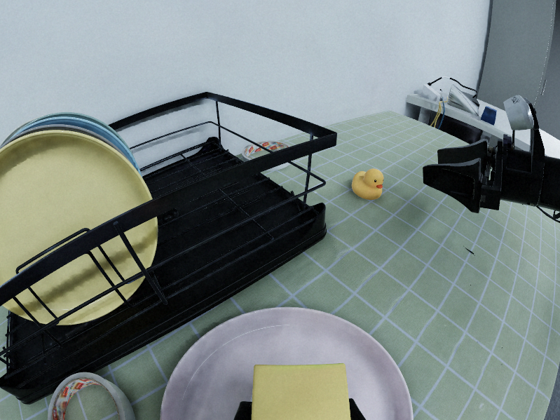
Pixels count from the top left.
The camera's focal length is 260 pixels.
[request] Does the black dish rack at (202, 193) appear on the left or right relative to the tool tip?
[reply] Should be left.
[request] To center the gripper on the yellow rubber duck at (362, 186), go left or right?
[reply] My answer: right.
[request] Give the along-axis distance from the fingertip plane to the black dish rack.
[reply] The black dish rack is 100 millimeters ahead.
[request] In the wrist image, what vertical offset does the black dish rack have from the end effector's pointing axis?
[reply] 80 millimeters up relative to the gripper axis.
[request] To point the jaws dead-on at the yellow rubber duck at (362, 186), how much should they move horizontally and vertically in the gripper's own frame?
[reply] You'd move 107 millimeters right and 75 millimeters up.
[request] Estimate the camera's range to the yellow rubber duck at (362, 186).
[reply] Looks like 351 millimeters.
